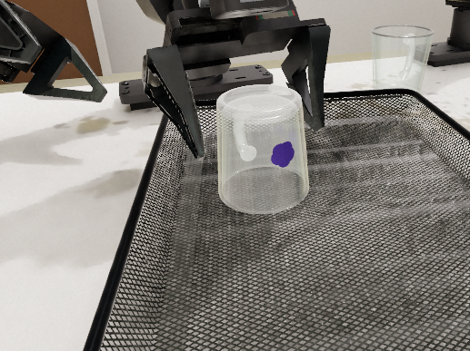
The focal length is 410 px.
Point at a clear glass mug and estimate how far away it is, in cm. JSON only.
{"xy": [263, 125], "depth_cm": 27.8}
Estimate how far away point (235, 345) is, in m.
0.21
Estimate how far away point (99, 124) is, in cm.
47.7
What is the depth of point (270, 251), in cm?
26.8
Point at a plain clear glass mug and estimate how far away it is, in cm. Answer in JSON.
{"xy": [392, 55], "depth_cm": 47.4}
